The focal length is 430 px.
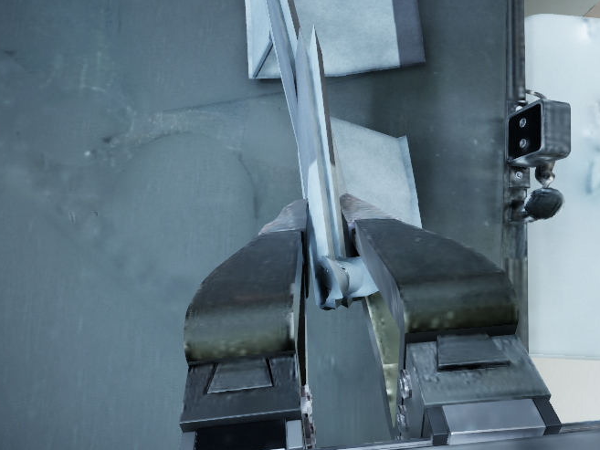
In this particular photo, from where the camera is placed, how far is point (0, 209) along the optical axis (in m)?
0.382

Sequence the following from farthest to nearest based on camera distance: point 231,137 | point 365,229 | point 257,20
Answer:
point 231,137, point 257,20, point 365,229

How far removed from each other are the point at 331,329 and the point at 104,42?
334mm

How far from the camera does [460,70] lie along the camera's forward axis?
0.397 meters

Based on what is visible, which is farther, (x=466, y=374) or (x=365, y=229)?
(x=365, y=229)

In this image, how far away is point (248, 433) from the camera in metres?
0.066

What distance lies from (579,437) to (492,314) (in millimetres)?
21

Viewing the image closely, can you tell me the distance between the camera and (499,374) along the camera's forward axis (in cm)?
6.9

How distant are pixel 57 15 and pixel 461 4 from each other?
1.244 feet

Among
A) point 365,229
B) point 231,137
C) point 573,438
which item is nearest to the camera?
point 573,438

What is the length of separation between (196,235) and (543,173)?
11.88 inches

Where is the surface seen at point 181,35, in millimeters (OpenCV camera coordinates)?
(-111, -177, 403)

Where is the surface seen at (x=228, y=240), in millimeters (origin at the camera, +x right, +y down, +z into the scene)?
(-63, 14, 377)

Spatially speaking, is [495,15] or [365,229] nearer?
[365,229]

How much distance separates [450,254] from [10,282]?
15.89 inches

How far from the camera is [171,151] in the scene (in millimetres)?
388

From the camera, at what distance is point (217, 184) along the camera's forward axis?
38.4 cm

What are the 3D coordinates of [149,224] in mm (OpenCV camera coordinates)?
(-133, -1, 379)

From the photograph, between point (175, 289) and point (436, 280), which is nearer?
point (436, 280)

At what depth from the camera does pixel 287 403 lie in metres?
0.068

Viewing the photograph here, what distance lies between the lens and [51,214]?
38.1 cm

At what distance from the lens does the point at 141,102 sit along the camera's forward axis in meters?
0.394
